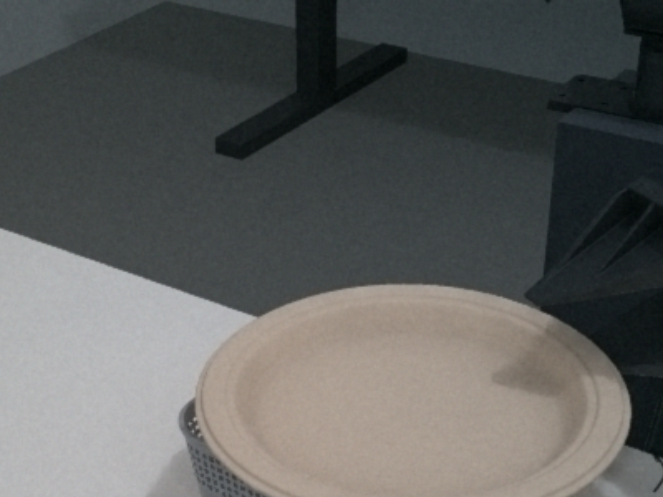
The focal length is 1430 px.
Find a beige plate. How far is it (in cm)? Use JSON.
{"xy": [391, 376], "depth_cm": 79.8}
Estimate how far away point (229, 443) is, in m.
0.72
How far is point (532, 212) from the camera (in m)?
2.69
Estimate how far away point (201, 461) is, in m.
0.77
